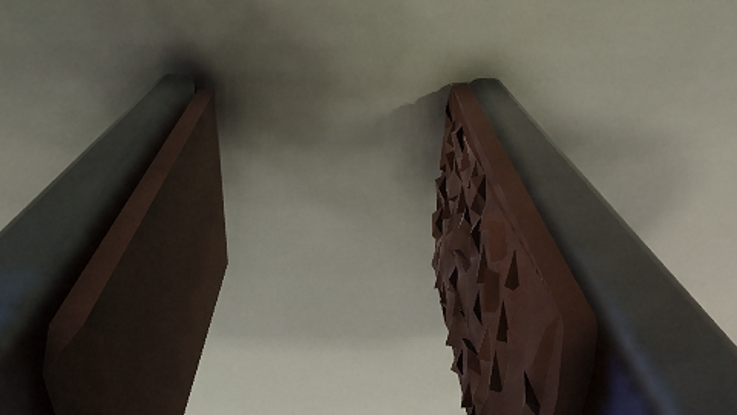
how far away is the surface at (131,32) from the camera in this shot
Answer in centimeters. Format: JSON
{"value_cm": 7.3}
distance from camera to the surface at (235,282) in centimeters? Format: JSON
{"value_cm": 13.5}
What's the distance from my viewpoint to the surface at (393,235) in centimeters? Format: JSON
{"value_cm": 11.7}
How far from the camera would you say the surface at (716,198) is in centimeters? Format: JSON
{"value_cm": 10.6}
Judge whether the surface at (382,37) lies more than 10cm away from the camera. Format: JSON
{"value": false}
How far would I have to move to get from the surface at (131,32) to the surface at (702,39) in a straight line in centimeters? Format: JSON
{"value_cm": 6.2}
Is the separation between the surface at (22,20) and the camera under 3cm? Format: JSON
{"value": false}
